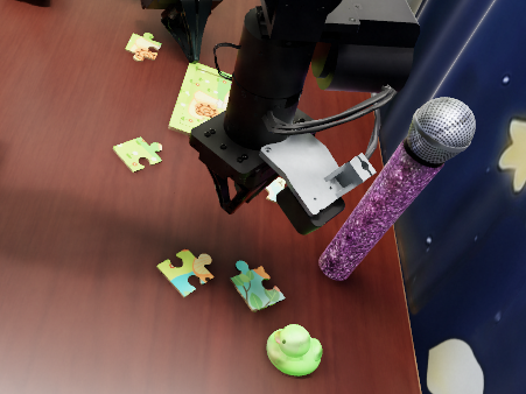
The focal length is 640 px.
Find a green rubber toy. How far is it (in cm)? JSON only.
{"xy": [296, 354], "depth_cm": 56.6}
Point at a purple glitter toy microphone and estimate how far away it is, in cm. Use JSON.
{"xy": [373, 218], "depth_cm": 60.2}
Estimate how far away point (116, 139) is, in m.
0.728
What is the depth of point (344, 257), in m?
0.645
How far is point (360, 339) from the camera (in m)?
0.629
